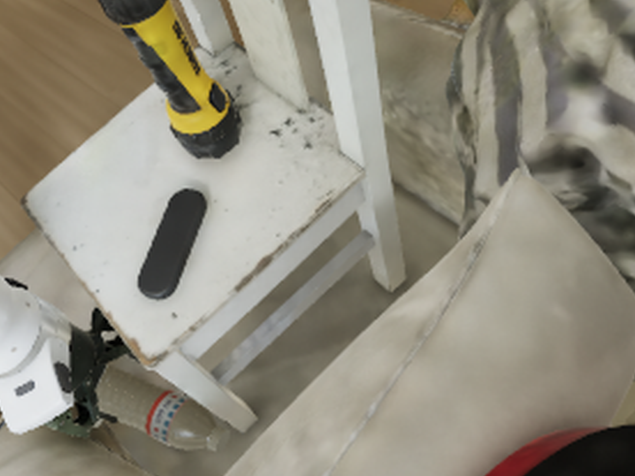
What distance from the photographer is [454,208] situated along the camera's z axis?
0.86m

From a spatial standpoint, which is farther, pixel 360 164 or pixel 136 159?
pixel 136 159

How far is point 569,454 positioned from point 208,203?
383mm

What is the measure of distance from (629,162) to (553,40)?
13.3cm

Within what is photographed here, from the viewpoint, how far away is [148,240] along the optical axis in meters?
0.59

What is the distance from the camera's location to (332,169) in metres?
0.59

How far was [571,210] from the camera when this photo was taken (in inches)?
20.14

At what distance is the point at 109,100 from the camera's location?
1.75m

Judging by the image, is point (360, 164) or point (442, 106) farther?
point (442, 106)

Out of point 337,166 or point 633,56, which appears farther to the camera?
point 337,166

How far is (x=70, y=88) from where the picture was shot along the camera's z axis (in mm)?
1818

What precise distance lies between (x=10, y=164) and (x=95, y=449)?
1285mm

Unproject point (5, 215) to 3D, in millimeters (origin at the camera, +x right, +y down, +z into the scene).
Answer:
(-838, -61, 1611)

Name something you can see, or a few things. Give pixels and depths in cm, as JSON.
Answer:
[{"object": "dark grey remote", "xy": [180, 208], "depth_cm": 58.8}, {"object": "white chair", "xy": [256, 244], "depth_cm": 56.6}, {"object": "torch", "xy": [215, 113], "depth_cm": 57.8}]

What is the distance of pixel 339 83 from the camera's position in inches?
19.70

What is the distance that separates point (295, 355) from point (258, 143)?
0.32 m

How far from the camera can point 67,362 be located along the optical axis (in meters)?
0.59

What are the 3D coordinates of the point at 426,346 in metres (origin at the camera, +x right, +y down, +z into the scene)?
(0.065, 0.067, 0.395)
